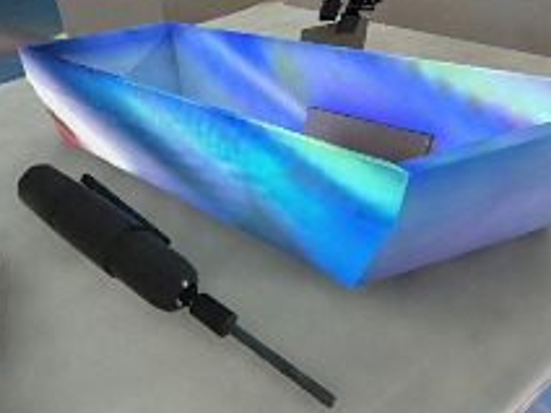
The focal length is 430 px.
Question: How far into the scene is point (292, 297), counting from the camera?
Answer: 23.2 centimeters.

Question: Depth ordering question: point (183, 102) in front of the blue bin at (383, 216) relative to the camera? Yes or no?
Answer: No.

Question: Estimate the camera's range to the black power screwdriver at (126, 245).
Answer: 21.5 centimeters.

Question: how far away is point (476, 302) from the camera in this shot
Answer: 23.8 centimeters.

